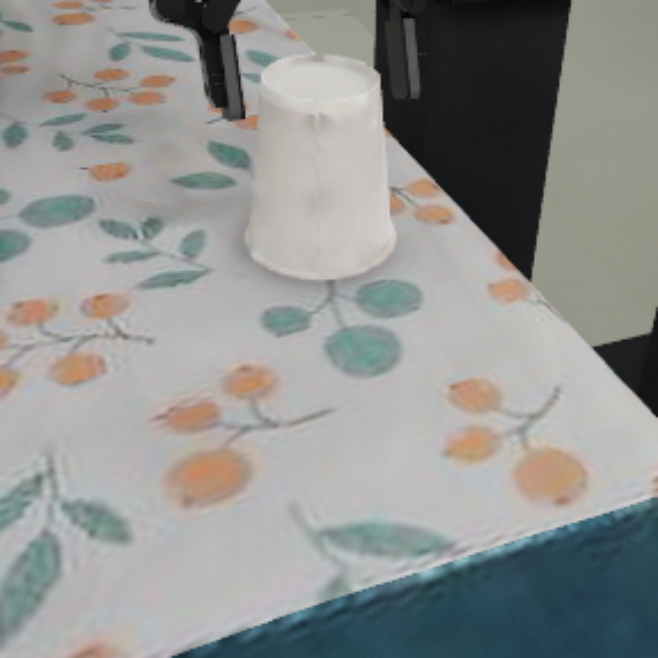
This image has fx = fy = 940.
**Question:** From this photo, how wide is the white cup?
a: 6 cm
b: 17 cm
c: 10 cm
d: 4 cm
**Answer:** a

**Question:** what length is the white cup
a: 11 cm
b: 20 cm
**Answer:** a

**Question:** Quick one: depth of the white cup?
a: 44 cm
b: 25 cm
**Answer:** a

